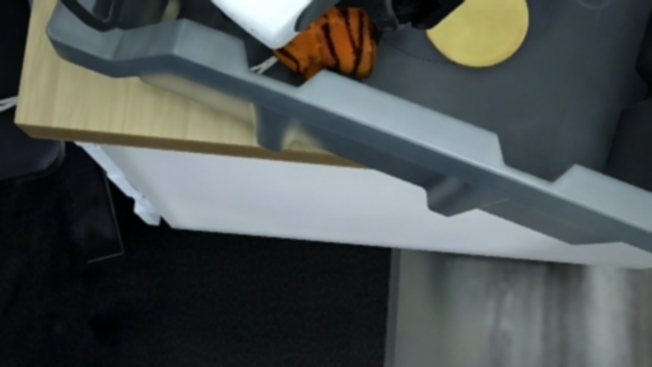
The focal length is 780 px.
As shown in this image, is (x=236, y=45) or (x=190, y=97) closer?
(x=236, y=45)

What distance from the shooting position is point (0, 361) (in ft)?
4.27

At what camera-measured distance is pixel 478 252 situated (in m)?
1.28

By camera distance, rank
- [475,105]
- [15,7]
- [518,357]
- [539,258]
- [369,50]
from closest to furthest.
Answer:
[369,50]
[475,105]
[15,7]
[539,258]
[518,357]

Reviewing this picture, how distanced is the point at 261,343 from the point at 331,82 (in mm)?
1061

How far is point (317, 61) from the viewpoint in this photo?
46.8cm

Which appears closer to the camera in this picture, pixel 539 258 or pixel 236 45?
pixel 236 45

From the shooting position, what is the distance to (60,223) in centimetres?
134.8

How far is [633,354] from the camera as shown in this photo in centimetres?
139.8

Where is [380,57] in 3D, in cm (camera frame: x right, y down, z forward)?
(3.5, -8.2, 50.9)

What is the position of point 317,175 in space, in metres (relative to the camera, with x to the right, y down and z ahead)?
(-0.008, -0.008, 0.731)

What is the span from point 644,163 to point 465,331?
959 mm

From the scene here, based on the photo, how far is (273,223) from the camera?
1.11 m

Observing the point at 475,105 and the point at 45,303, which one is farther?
the point at 45,303

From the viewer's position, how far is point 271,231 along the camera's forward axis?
1209 mm

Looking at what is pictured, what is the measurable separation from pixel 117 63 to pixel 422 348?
42.56 inches

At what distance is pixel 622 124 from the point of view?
0.51 m

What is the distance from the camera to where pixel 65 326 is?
1.32 m

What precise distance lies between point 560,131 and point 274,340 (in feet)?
3.02

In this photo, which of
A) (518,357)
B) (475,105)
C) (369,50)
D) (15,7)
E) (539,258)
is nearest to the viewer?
(369,50)

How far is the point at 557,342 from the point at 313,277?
0.45m

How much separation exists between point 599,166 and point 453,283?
90.3cm

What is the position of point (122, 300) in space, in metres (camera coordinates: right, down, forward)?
(-0.348, 0.200, 1.335)
